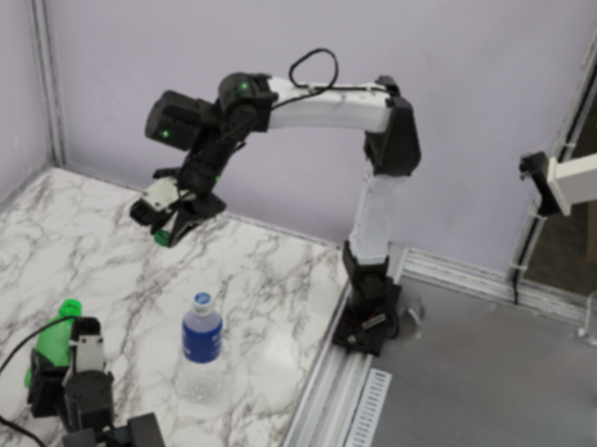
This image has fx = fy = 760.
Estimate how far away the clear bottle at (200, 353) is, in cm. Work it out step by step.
Real size ≈ 6.1 cm
Opposite edges: (182, 353), (222, 353)
Size in the image = 222 − 182 = 40 px
Depth = focal length × real size ÷ size in the image = 760 × 6.1 ÷ 40 = 115.9 cm
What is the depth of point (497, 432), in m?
1.244
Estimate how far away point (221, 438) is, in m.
1.177
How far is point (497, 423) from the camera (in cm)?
125.7
